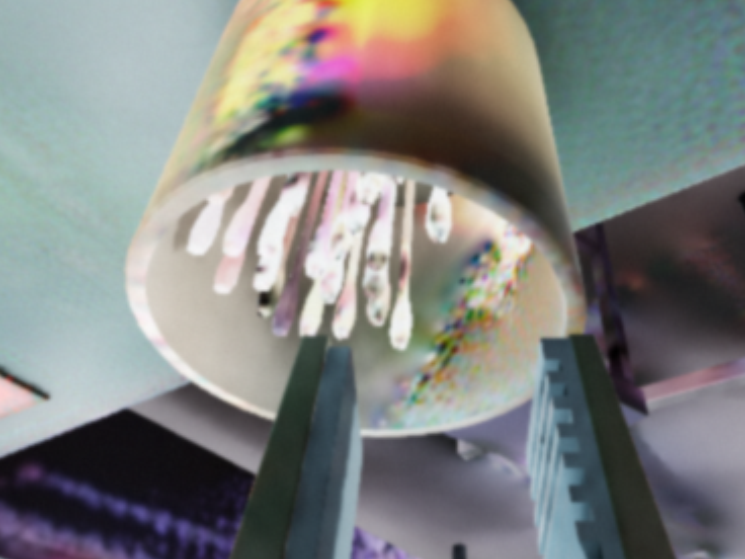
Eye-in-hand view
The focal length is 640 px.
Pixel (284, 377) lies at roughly 147 millimetres from the camera.
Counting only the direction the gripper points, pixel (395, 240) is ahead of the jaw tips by 93 millimetres.
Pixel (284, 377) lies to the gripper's left.
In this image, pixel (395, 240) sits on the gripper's left.
